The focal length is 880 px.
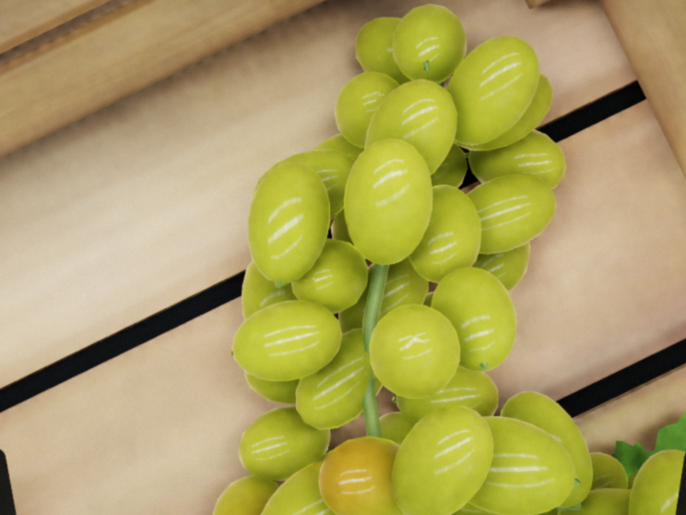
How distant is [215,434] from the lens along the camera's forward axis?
25.6cm

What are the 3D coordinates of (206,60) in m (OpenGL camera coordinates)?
(-0.039, 0.057, -0.257)

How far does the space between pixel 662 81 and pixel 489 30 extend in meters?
0.05

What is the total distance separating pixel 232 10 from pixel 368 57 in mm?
37

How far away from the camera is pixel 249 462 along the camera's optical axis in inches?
8.98

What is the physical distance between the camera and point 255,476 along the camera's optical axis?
0.753 feet

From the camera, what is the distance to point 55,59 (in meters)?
0.21

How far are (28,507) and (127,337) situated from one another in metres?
0.06

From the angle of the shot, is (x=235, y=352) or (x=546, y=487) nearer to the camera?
(x=546, y=487)

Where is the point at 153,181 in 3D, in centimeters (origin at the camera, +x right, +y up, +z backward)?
(-5.4, 2.2, -25.7)

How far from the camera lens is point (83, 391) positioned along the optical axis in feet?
0.84

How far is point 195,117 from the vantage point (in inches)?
10.10

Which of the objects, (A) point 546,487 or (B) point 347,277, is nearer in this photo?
(A) point 546,487

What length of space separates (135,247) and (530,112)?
0.12 meters

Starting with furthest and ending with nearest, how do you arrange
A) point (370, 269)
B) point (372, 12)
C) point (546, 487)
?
point (372, 12) → point (370, 269) → point (546, 487)

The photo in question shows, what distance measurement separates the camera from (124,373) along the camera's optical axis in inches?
10.12

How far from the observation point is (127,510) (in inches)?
10.11

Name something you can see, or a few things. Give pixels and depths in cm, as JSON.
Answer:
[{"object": "green grapes", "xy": [506, 478], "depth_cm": 17.6}]
